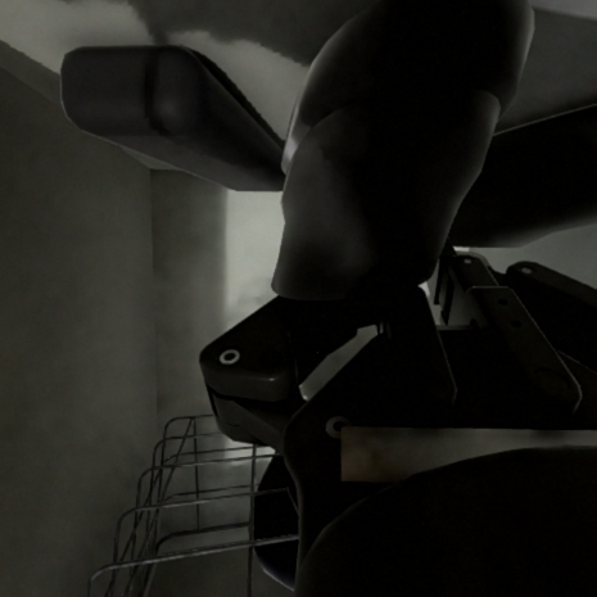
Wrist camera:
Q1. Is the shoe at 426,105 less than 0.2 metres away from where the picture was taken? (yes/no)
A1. yes

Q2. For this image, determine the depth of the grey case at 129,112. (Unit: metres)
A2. 0.130 metres

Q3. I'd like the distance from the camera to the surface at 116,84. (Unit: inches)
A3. 5.1 inches

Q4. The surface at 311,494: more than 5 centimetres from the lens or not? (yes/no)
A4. yes

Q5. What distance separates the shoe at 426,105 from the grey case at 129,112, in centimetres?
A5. 10.7 centimetres

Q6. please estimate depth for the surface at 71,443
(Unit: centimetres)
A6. 22.7 centimetres

